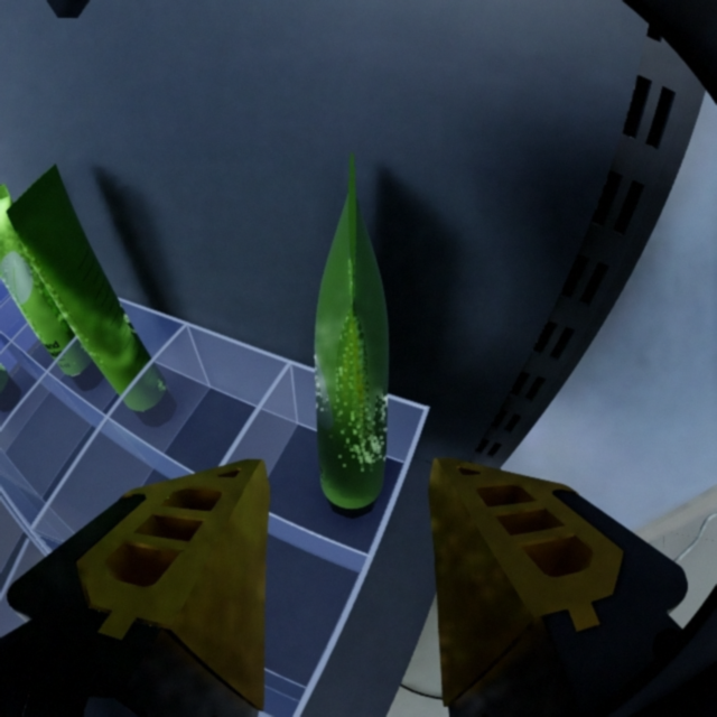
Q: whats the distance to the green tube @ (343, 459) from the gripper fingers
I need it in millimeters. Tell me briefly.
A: My estimate: 7mm.
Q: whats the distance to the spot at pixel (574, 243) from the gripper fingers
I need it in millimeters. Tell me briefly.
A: My estimate: 83mm.
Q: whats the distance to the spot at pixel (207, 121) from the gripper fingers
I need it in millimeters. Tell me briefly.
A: My estimate: 111mm.
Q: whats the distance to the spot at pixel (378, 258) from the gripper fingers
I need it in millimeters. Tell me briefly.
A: My estimate: 62mm.
